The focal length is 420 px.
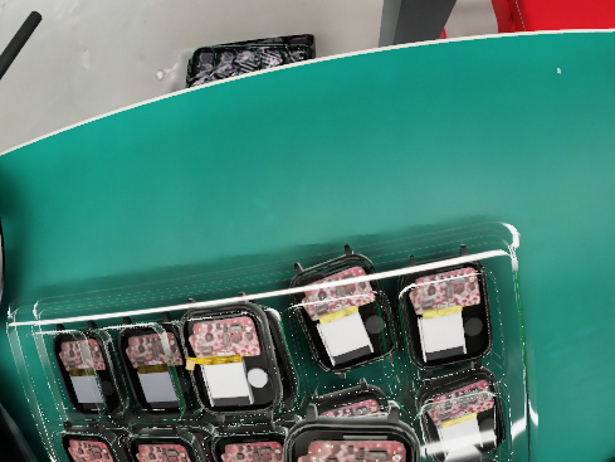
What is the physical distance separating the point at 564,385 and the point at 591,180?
0.340ft

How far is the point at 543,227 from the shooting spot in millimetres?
172

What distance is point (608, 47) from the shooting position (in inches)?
6.36

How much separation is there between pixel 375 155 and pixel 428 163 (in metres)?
0.024

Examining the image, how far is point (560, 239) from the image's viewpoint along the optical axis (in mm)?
171

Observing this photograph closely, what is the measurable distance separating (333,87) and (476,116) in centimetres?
6.5

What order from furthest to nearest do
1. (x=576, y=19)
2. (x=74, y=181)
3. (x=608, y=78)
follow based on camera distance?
(x=576, y=19), (x=74, y=181), (x=608, y=78)

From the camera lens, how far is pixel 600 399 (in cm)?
17.1

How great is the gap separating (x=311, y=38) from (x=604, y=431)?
790 mm

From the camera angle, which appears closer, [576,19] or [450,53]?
[450,53]

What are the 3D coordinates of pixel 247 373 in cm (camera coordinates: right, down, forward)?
(-2.6, 5.8, 16.5)

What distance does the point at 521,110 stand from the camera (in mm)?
170

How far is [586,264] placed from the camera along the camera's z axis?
0.170 meters

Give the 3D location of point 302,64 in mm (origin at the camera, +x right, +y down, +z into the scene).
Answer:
(-3, -75, 181)

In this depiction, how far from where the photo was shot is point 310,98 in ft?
0.596

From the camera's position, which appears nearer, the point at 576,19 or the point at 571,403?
the point at 571,403

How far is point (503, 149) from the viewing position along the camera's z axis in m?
0.172
